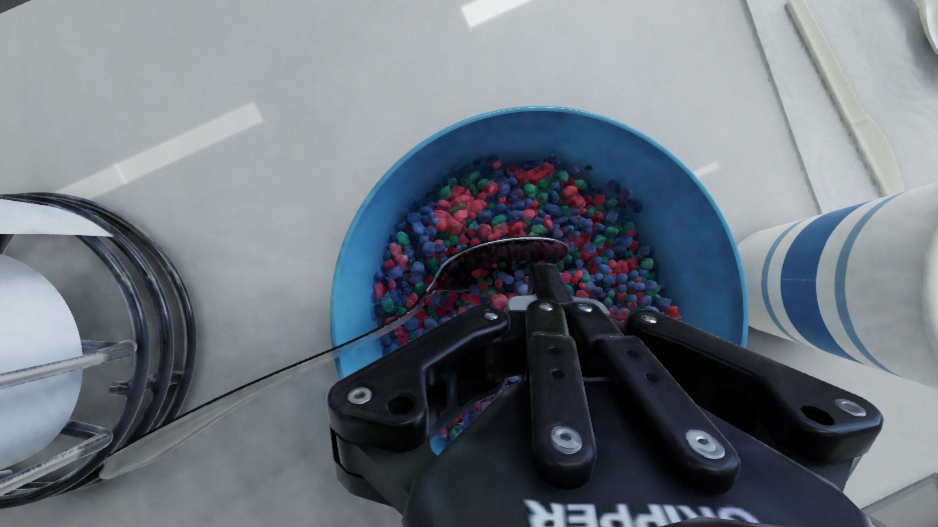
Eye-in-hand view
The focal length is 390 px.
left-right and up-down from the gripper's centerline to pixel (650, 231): 60mm right, 13mm up.
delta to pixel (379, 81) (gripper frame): 83mm left, 82mm up, 98mm forward.
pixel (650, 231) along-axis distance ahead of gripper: 32mm.
